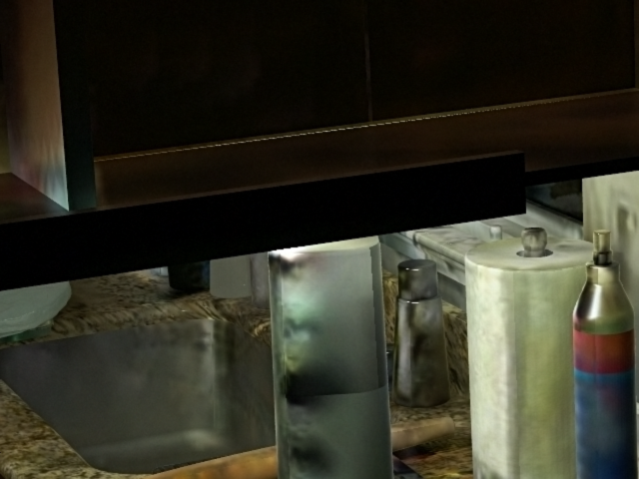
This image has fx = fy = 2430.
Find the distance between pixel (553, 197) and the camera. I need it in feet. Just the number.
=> 10.4
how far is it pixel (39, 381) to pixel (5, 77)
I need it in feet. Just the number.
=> 4.8
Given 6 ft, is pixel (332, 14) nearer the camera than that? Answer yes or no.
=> No
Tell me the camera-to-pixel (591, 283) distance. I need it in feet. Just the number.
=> 8.5
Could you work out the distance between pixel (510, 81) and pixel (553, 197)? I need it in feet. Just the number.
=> 1.9
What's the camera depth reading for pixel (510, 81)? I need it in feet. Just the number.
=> 8.5
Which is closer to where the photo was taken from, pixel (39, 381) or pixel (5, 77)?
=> pixel (5, 77)
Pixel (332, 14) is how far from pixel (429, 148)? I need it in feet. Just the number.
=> 0.7
